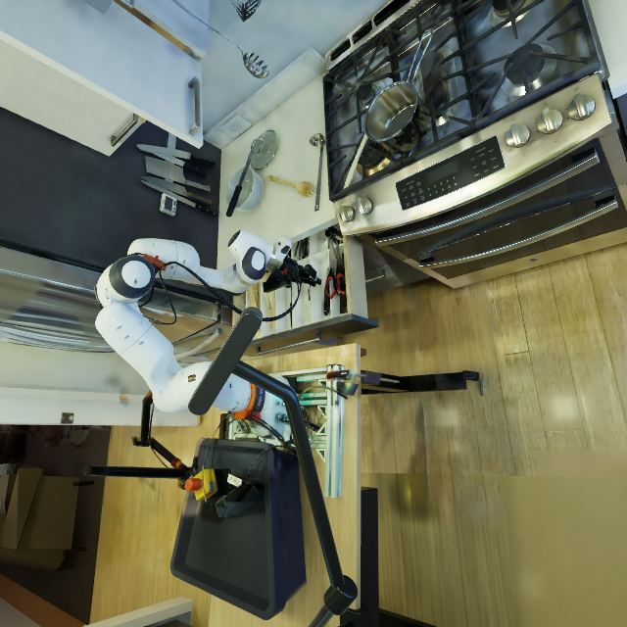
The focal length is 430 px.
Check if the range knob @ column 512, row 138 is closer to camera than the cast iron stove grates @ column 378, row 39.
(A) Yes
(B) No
A
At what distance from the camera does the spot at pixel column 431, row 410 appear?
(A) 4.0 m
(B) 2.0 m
B
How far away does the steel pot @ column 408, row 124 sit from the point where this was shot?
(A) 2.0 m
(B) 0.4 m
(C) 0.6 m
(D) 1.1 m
D
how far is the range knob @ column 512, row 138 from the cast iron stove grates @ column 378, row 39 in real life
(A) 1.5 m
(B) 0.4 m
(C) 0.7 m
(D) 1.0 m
C
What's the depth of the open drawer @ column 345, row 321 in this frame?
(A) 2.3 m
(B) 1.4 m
B
